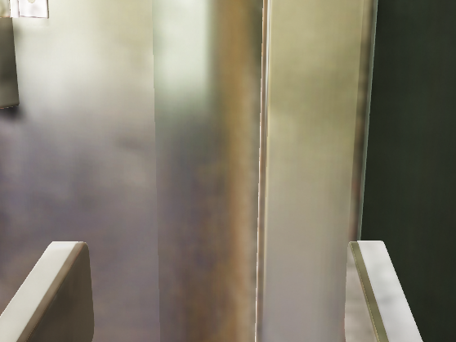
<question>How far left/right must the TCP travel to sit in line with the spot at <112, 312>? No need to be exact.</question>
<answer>Approximately 2 inches left.</answer>
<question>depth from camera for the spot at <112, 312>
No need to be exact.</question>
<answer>Close to 9 inches.</answer>
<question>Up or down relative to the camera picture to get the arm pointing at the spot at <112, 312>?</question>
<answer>Down, in its own frame.</answer>
